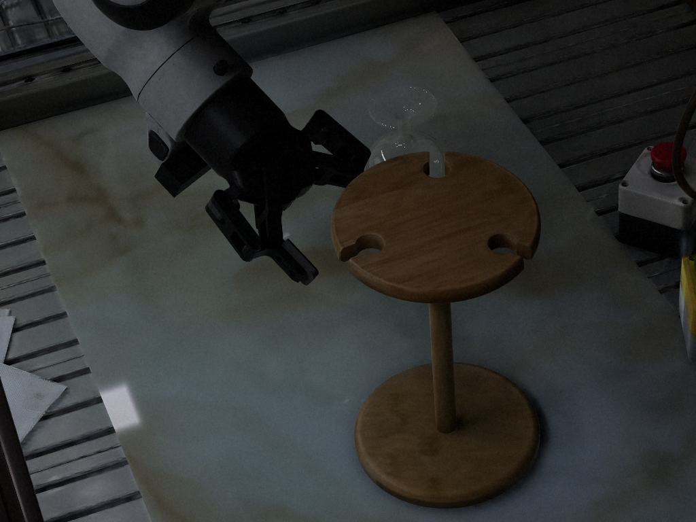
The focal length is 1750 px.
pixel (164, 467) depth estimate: 1.48 metres
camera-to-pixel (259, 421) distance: 1.52 metres
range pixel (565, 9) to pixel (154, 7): 0.74 metres
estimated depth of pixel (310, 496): 1.45 metres
